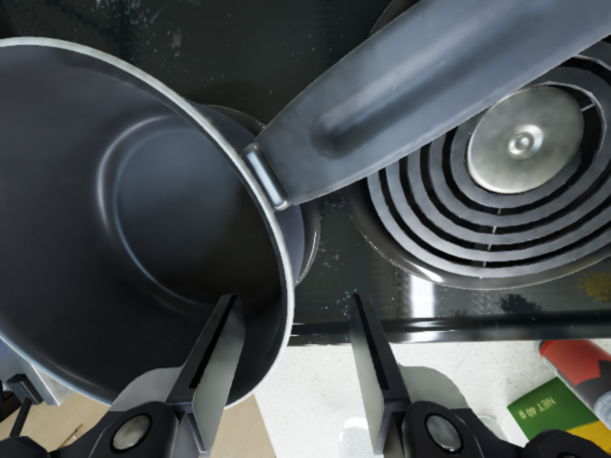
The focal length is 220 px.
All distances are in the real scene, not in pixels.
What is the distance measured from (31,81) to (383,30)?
0.14 meters

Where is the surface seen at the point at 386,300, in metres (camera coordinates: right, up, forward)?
(0.075, -0.066, 0.203)

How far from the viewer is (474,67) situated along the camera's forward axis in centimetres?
6.1

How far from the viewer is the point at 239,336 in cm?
8.0

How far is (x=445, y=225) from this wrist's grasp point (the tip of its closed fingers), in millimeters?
132

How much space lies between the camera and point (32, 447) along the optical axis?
3.7 cm

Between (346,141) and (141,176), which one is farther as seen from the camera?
(141,176)

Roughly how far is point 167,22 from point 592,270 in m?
0.37

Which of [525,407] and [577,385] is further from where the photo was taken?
[525,407]

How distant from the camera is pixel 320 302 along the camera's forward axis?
215 millimetres

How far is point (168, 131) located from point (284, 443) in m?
0.49

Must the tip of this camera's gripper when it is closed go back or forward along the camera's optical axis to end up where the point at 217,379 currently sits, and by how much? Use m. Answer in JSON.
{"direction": "back", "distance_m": 0.027}

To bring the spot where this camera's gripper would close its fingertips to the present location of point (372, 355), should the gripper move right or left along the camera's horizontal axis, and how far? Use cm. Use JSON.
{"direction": "right", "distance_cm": 2.0}

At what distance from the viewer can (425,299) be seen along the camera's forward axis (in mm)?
197

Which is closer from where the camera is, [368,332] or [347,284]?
[368,332]

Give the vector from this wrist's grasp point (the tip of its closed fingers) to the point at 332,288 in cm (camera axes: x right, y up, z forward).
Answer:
(2.9, -2.4, 12.2)

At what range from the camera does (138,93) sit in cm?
11.6

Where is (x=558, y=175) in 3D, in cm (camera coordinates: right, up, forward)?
(16.0, 3.4, 13.9)

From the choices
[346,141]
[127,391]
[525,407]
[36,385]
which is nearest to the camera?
[127,391]

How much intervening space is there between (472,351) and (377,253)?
0.20 metres

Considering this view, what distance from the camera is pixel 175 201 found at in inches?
7.09

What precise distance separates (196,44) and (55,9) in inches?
4.47

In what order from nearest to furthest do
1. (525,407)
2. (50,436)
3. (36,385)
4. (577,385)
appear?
(577,385), (525,407), (36,385), (50,436)

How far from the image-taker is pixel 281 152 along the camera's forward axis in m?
0.09

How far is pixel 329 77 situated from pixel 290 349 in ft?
1.04

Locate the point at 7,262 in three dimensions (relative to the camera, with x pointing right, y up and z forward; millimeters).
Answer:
(-188, -21, 138)

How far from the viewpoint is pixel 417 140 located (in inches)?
2.84
